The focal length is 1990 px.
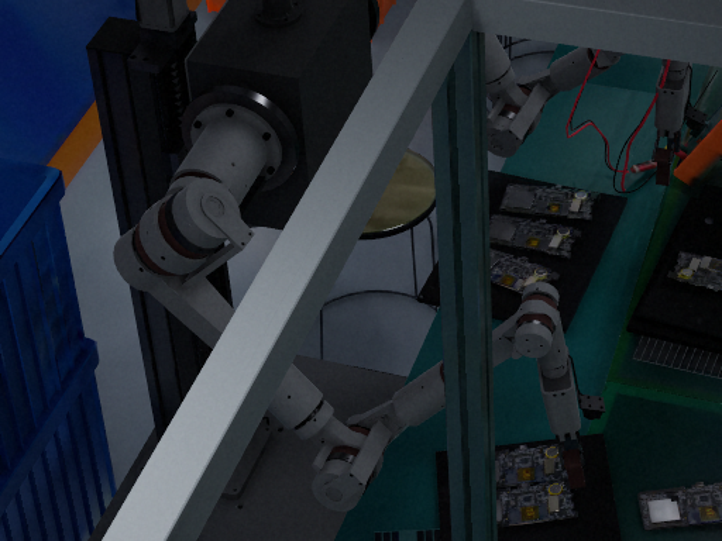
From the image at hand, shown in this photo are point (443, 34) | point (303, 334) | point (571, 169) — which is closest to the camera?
point (303, 334)

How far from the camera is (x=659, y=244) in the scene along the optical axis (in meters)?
3.214

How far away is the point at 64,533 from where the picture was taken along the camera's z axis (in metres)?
3.688

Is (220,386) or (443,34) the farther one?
(443,34)

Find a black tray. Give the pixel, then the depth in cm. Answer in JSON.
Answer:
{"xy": [600, 224], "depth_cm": 327.3}

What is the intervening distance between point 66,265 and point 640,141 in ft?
3.363

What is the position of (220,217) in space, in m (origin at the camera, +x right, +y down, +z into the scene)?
(-0.176, -0.066, 2.486)

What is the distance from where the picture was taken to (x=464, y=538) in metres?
2.146

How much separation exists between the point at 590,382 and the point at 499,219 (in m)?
0.398

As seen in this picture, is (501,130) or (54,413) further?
(54,413)

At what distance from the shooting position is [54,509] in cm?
361.3

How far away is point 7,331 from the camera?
130.63 inches

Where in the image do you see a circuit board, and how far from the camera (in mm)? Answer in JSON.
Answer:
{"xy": [537, 498], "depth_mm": 2799}

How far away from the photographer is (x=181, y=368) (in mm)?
3186

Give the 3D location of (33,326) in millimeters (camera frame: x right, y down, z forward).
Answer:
(-559, 95, 3387)

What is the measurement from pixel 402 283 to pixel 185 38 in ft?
5.147

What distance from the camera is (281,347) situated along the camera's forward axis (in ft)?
4.532

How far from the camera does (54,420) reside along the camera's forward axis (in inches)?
138.50

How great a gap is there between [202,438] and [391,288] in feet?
9.872
